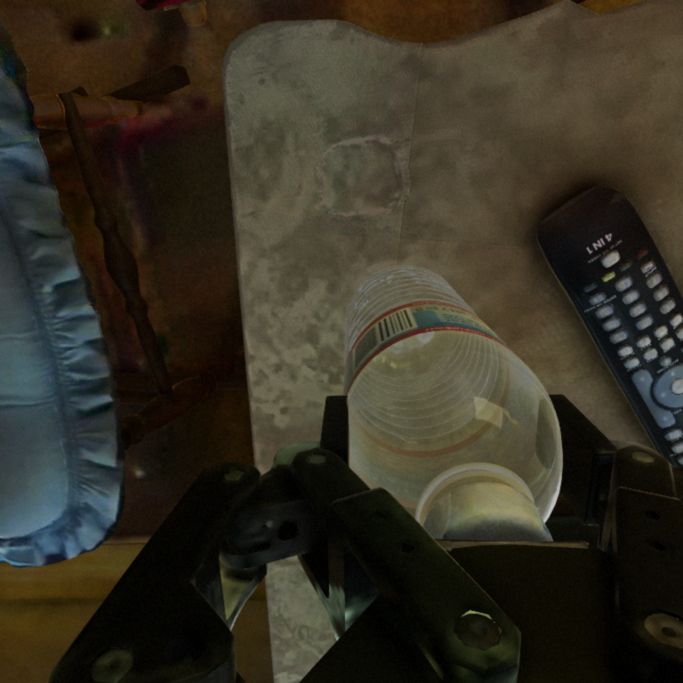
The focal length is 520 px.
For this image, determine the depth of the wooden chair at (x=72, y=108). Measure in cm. ~57.1 centimeters.
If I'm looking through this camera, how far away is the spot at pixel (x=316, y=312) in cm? ~29.8 centimeters.
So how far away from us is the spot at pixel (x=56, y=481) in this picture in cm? ~45.7 centimeters.
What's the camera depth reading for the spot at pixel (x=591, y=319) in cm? ~27.2 centimeters.
